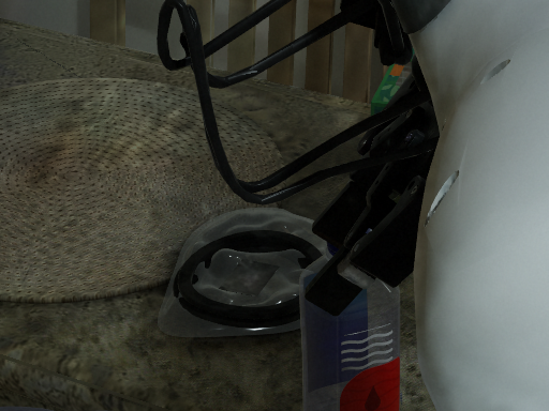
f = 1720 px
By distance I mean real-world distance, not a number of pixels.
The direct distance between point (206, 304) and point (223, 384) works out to 8 centimetres.
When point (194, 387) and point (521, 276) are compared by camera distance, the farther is point (194, 387).
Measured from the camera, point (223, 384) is 129 centimetres away.
